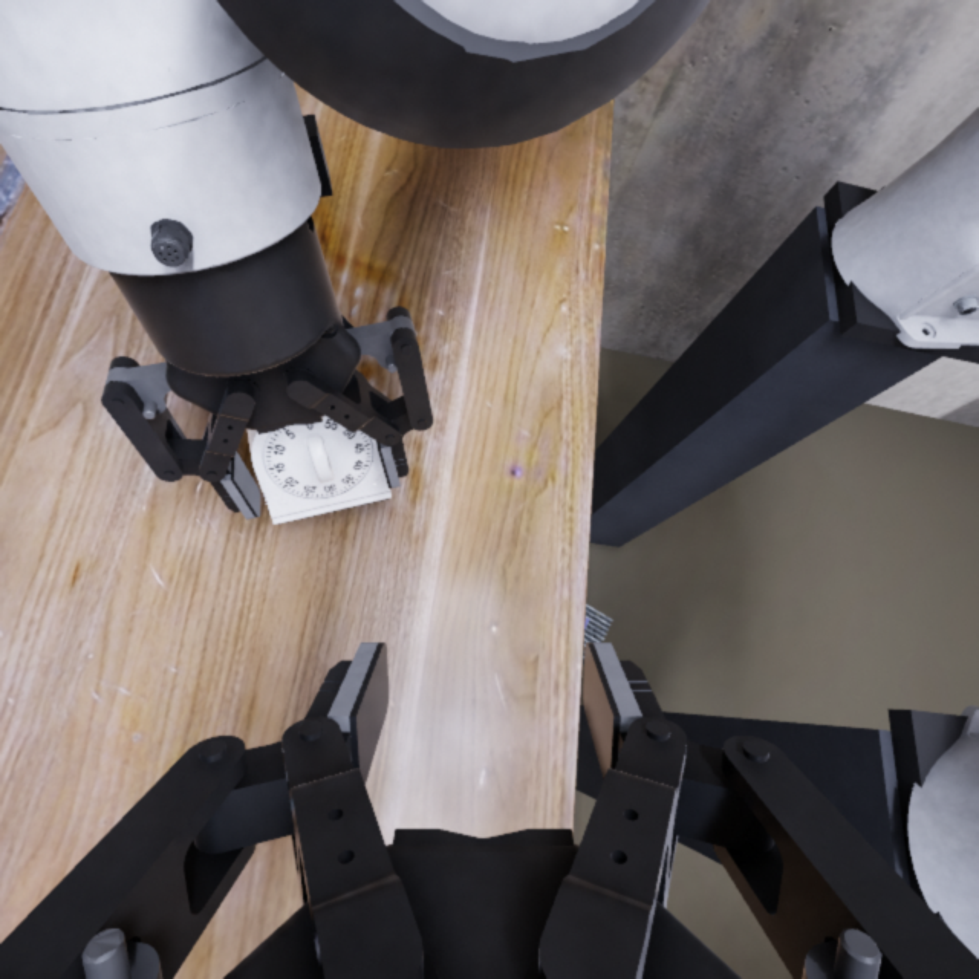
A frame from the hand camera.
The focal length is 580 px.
[request] How should I move — left/right, up/down — so the gripper aims at the point at (424, 247)?
Options: 0.054 metres to the left / 0.174 metres up | 0.054 metres to the right / 0.174 metres down | 0.054 metres to the right / 0.174 metres up | 0.054 metres to the left / 0.174 metres down
[reply] 0.054 metres to the left / 0.174 metres up
[request] How big is the sideways gap from the hand to the point at (384, 580), and which way?
Options: 0.070 metres to the right | 0.070 metres to the left
[reply] 0.070 metres to the left
[request] The point at (9, 907) sits on which side of the fingers, left or right?
Options: right | left
[reply] left
[request] Project the fingertip-to-point at (384, 580) vector onto the approach axis: how long is it?
Options: 0.220 metres | 0.113 metres
[reply] 0.220 metres
[request] Depth of the point at (9, 907) from the viewer?
Options: 0.177 metres | 0.307 metres | 0.102 metres
[reply] 0.307 metres
